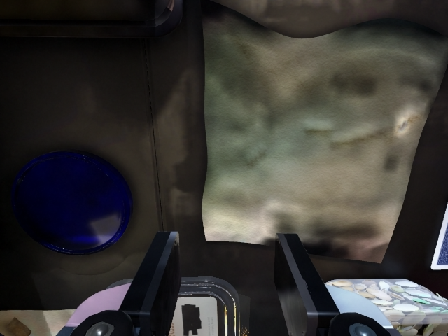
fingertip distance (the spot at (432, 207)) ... 216 millimetres
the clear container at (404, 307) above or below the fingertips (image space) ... below
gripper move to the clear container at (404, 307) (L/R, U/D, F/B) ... 134 millimetres to the right; 96 millimetres down; 73 millimetres forward
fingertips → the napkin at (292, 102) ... 132 millimetres
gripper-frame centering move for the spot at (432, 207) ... 178 millimetres to the right; 35 millimetres down
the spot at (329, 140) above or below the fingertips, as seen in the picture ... above
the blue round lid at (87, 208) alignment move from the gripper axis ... 109 millimetres to the left; 28 millimetres down
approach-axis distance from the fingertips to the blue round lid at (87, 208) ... 101 millimetres
